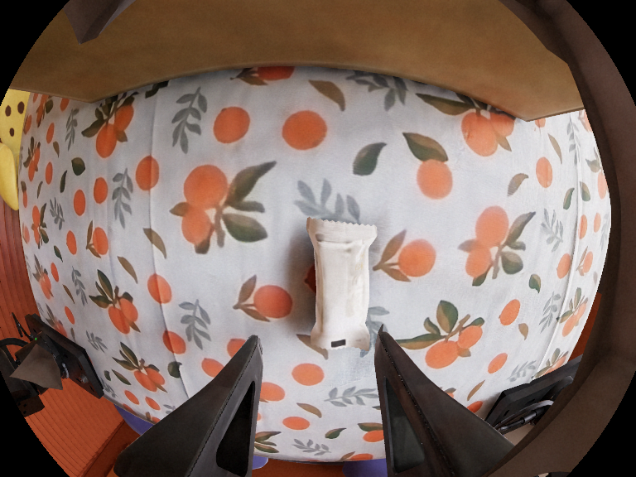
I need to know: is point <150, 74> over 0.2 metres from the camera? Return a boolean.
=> False
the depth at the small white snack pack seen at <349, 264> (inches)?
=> 4.2 inches.
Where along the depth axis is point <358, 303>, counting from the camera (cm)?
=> 11.1 centimetres.
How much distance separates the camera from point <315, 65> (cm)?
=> 9.8 centimetres.
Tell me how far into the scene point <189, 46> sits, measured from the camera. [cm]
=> 6.9 centimetres.
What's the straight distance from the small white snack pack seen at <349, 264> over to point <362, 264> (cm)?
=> 0.7 centimetres.
